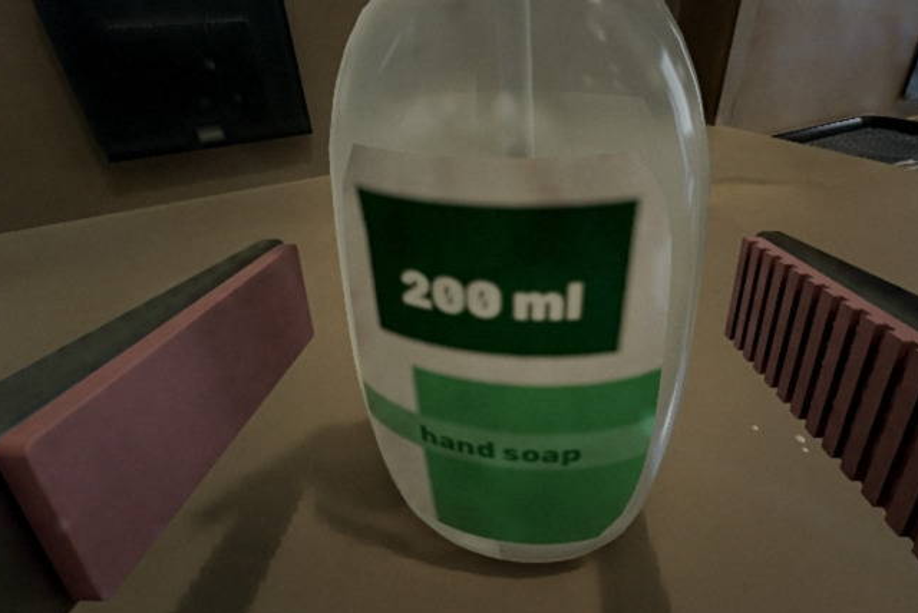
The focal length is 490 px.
**Question:** Say how far the tool tip is from the surface at (73, 71).
[1] 311 mm [2] 1425 mm [3] 666 mm
**Answer:** [1]

**Question:** In its own camera frame, must the tool tip rise or drop to point straight at the surface at (258, 104)?
[1] down [2] up
**Answer:** [2]

**Question:** What is the depth gap between the gripper fingertips and the surface at (258, 104), along the approach direction only?
[1] 241 mm [2] 499 mm
**Answer:** [1]

